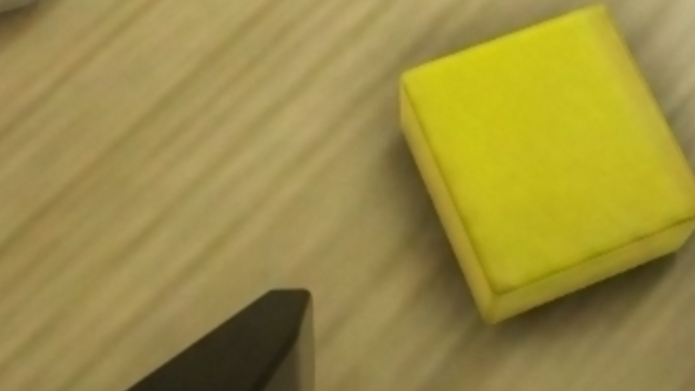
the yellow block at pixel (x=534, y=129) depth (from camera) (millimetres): 137
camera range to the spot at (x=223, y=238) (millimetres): 153
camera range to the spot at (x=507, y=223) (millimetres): 133
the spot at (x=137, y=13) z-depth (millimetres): 165
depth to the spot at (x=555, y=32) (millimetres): 141
